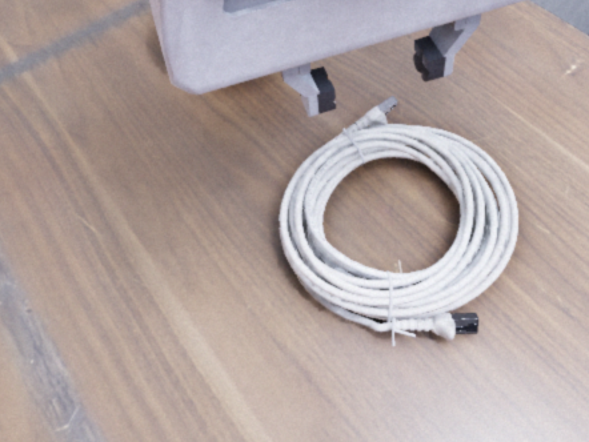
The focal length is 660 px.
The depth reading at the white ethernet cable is 39.1 cm.
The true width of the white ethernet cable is 14.8 cm.
